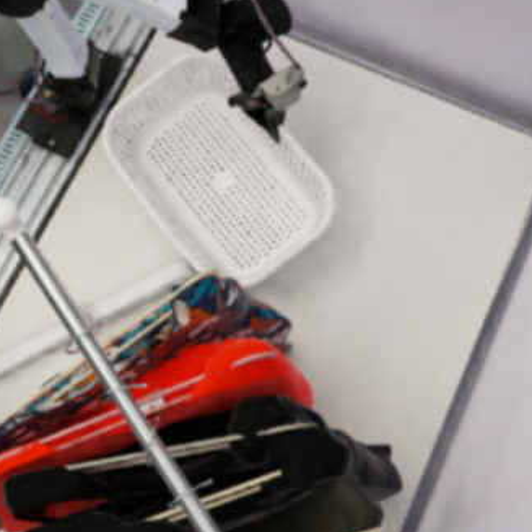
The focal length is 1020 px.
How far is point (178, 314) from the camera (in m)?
1.157
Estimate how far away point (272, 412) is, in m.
1.112
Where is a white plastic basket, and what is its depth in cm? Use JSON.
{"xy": [287, 173], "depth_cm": 163.3}
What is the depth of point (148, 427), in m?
1.021
